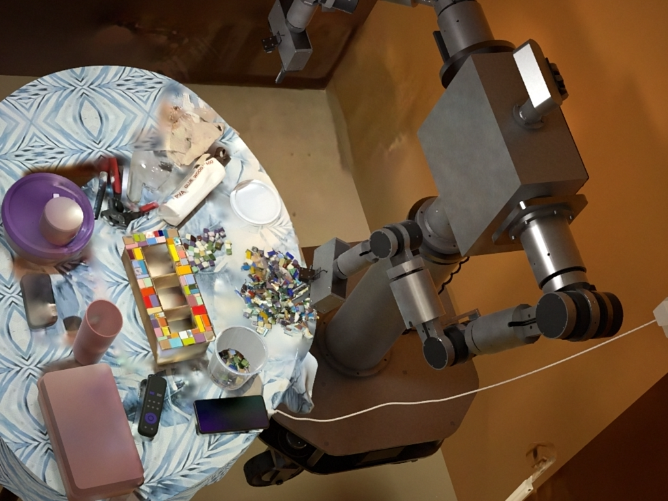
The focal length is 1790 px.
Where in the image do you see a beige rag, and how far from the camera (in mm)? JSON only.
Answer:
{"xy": [185, 141], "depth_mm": 4128}

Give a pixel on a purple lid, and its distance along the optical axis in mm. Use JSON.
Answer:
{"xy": [23, 226], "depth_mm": 3794}

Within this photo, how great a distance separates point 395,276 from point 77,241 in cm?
68.8

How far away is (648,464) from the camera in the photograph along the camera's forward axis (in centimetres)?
381.9

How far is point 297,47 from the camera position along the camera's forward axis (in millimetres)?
3895

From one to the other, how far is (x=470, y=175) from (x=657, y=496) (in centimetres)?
79.3

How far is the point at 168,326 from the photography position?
377.2 cm

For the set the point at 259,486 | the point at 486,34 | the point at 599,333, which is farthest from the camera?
the point at 259,486

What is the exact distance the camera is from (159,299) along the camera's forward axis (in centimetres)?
379.9

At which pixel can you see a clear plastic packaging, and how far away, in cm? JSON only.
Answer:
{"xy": [161, 167], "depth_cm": 406.6}

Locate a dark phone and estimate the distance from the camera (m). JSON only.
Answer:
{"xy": [235, 413], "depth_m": 3.816}

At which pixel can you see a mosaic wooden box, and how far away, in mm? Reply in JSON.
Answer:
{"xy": [162, 252], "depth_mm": 3956}

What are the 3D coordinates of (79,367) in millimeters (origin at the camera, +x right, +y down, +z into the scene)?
(-520, 239, 3656)

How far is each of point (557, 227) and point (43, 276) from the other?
1092 mm

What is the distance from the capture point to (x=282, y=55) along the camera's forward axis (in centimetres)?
395.1

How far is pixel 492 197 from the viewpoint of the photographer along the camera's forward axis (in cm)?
366.8

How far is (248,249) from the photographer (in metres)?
4.041

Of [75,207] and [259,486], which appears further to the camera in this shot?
[259,486]

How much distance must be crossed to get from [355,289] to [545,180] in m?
0.834

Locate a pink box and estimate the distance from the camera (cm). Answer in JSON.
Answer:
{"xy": [92, 468], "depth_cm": 355.7}

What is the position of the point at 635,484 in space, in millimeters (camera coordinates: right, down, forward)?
(652, 506, 3870)

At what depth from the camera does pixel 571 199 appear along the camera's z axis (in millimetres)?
3613

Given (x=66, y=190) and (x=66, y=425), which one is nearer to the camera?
(x=66, y=425)
